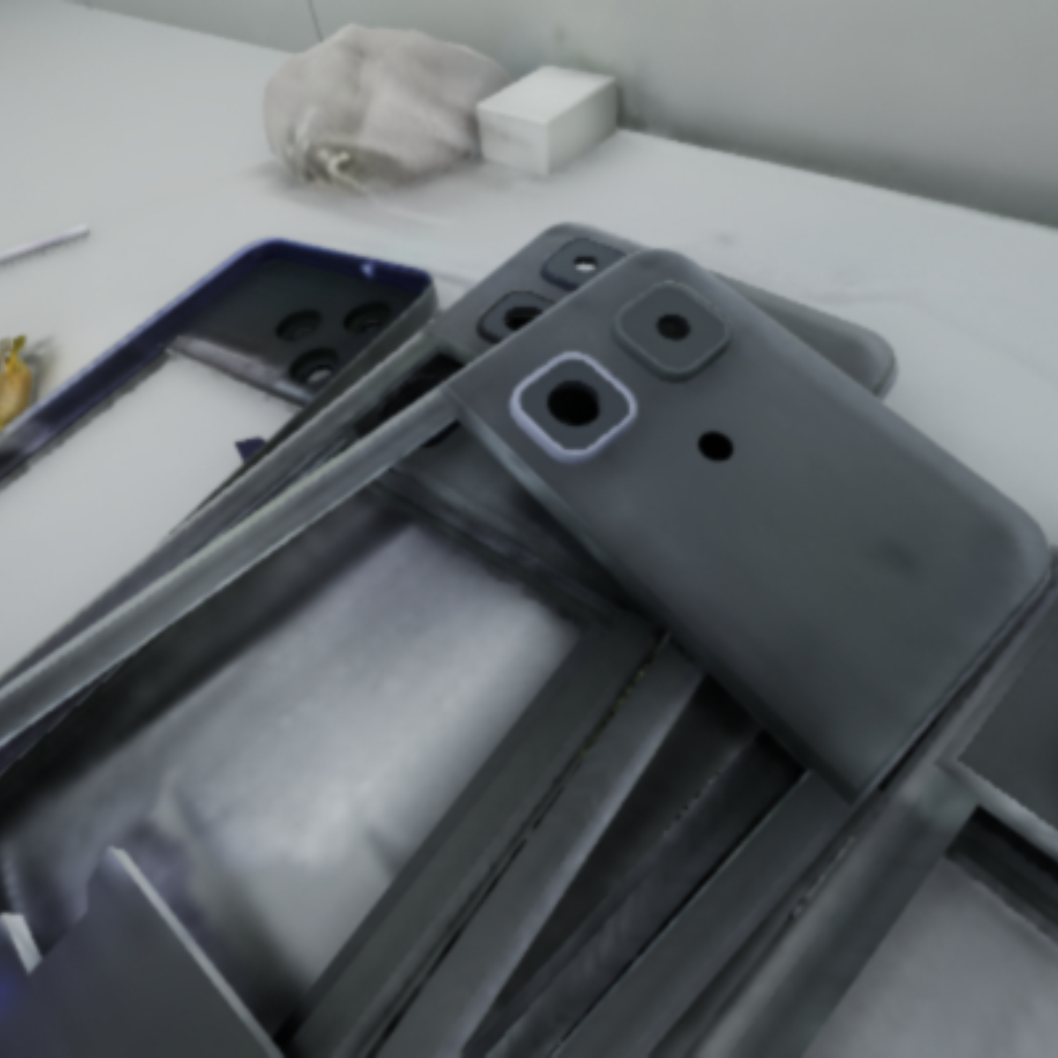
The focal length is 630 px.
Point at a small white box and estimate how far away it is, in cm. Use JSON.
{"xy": [540, 128], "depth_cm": 21.5}
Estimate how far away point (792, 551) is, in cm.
8.9
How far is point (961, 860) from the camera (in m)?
0.09
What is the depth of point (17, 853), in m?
0.11
